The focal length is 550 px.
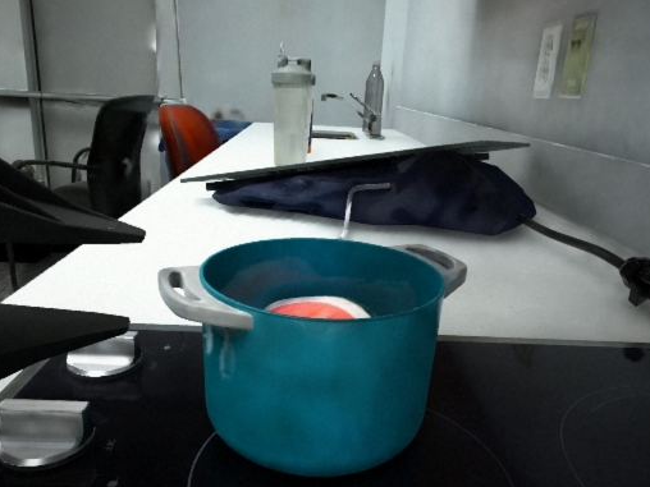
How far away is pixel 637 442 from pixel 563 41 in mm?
782

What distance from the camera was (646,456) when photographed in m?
0.264

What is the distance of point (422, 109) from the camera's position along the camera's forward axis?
1.929m

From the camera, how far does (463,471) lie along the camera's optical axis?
24.6cm

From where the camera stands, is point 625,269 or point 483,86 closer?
point 625,269

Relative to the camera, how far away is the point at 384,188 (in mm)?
678

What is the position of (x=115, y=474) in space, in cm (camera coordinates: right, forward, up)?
(-9.0, 23.0, -9.9)

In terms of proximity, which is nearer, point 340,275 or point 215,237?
point 340,275

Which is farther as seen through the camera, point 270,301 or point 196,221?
point 196,221

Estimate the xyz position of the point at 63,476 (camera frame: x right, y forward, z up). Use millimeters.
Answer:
(-111, 228, -99)

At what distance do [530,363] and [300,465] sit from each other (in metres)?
0.192

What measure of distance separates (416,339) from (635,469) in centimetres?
13.1

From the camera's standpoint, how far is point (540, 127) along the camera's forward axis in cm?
95.9

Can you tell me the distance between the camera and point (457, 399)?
304 millimetres

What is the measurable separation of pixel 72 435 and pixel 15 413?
0.026 metres

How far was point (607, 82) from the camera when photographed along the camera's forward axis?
756 mm

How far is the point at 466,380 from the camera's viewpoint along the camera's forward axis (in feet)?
1.069
